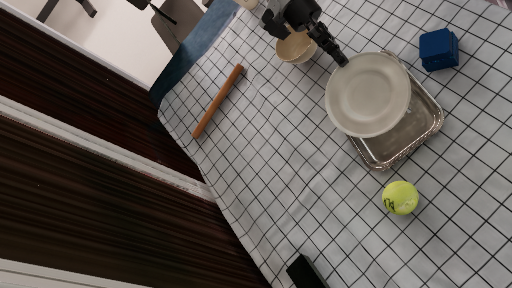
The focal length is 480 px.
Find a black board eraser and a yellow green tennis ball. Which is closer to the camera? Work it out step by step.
Black board eraser: pixel (300, 275), depth ≈ 97.8 cm
Yellow green tennis ball: pixel (402, 200), depth ≈ 87.5 cm
Compare the depths: 87.5 < 97.8
Answer: yellow green tennis ball
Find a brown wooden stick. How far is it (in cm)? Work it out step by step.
Position in the image: (222, 94)
Edge pixels: (194, 137), (240, 64)
Size in the image = √((240 - 194)² + (137 - 64)²) = 86 px
Physical size ≈ 24.9 cm
Depth = focal length × physical size / size in the image = 480 × 24.9 / 86 = 139.0 cm
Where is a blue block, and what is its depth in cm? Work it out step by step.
Position in the image: (439, 52)
Edge pixels: (419, 54), (457, 45)
Size in the image = √((457 - 419)² + (54 - 45)²) = 39 px
Physical size ≈ 8.2 cm
Depth = focal length × physical size / size in the image = 480 × 8.2 / 39 = 100.9 cm
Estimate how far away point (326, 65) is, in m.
1.189
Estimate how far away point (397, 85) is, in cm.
96.5
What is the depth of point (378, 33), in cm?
112.3
